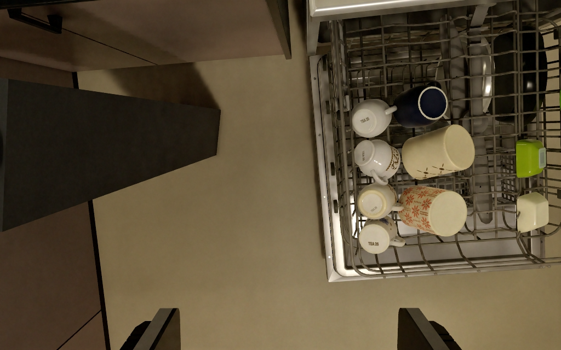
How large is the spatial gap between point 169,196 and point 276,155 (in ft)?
1.192

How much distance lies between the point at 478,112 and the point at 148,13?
23.98 inches

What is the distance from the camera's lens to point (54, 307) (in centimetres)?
113.0

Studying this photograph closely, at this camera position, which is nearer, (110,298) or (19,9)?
(19,9)

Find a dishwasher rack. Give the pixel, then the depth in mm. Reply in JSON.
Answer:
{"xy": [456, 74], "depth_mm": 839}

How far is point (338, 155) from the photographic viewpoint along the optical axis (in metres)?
1.052

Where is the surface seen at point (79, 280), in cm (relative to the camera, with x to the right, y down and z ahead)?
(-57.2, 30.1, 125.5)

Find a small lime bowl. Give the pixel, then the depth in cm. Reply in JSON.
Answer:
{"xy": [528, 167], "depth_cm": 78.1}

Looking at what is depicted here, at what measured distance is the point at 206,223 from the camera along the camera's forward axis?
1395 mm

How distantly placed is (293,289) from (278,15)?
2.958 feet

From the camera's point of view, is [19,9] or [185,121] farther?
[185,121]

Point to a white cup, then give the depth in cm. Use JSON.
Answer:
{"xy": [382, 198], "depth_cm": 76.4}

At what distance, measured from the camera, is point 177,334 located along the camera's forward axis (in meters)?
0.169

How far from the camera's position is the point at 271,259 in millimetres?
1396

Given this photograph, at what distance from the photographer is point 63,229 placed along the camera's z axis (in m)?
1.195

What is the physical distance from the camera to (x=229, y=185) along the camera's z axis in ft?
4.514

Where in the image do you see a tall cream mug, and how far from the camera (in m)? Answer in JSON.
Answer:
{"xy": [434, 145], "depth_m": 0.737}

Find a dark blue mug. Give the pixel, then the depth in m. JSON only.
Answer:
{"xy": [431, 102], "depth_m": 0.741}

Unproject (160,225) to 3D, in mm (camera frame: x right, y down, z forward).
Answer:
(-383, 161, 1405)

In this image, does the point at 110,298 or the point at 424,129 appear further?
the point at 110,298

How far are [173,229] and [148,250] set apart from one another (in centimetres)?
11.1

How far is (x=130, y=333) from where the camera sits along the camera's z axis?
4.775 feet
